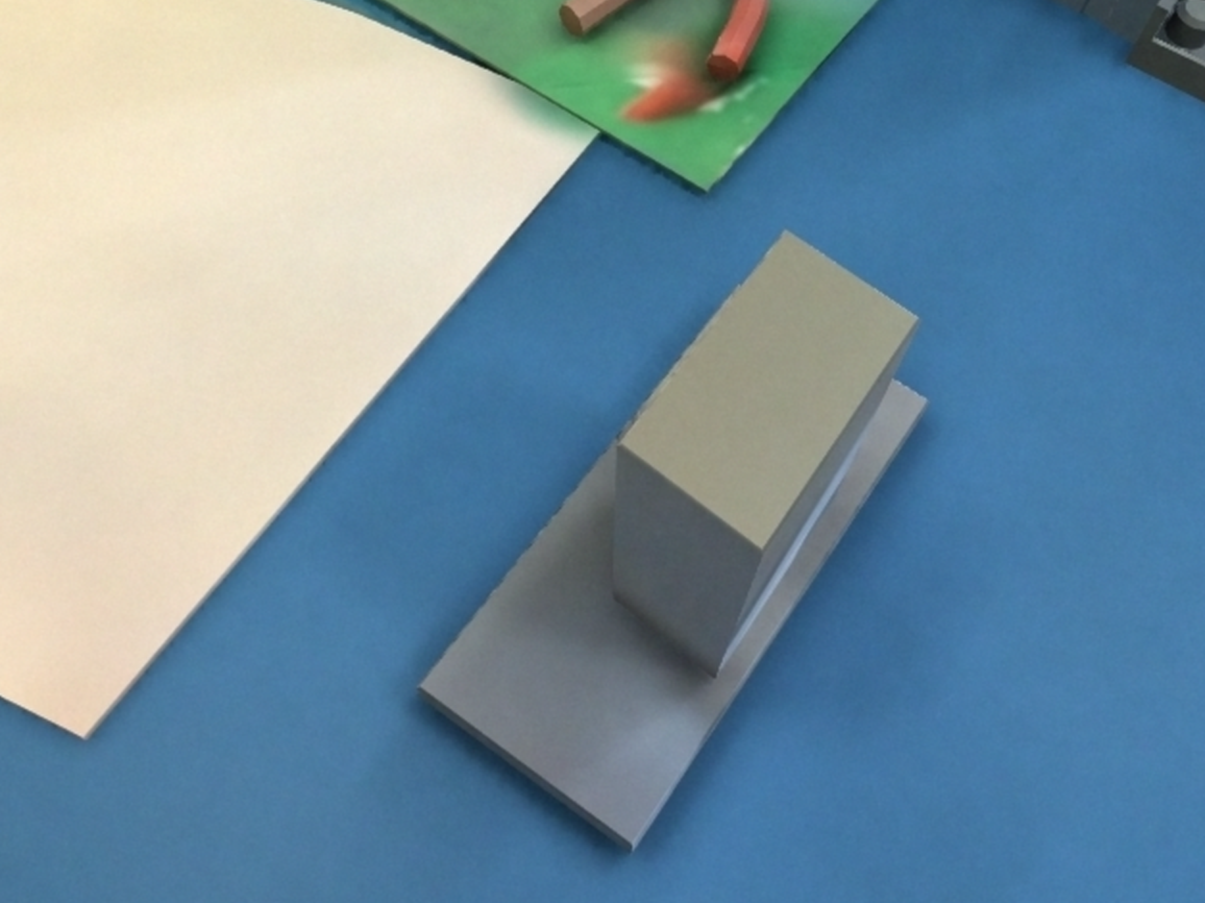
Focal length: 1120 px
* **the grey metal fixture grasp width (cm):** 6.4
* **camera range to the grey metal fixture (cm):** 26.7
